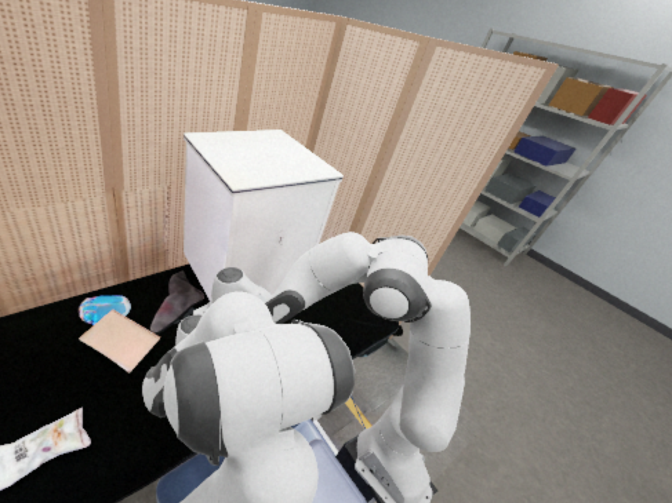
the depth at the spot at pixel (76, 255)?
1209mm
the depth at the white snack bag seen at (21, 460)?
684mm
the depth at the tan spiral notebook seen at (108, 332)?
1003mm
the depth at the spot at pixel (243, 159)?
1035mm
the depth at the spot at pixel (295, 130)?
1667mm
the depth at the spot at pixel (115, 374)?
936mm
What depth would a depth sensor at the camera report for the spot at pixel (26, 206)?
998mm
